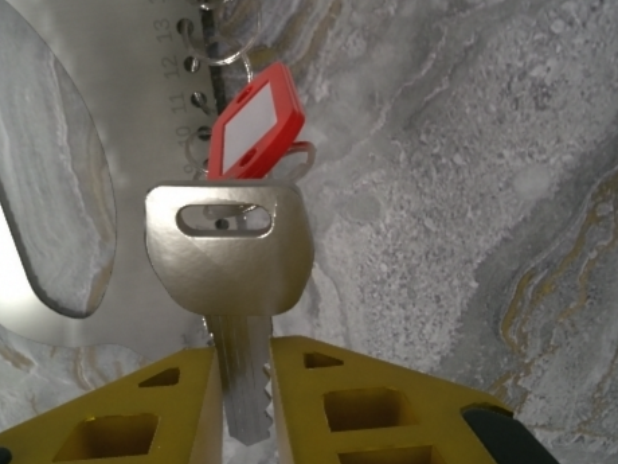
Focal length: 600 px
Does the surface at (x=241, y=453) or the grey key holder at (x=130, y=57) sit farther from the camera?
the surface at (x=241, y=453)

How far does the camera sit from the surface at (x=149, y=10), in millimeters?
147 mm

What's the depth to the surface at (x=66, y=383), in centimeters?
20.2 cm

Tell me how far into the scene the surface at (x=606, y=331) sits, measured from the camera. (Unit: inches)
8.9 in

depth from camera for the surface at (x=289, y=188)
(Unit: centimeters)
8.0 cm

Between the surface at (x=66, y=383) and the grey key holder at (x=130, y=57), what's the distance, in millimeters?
114 mm

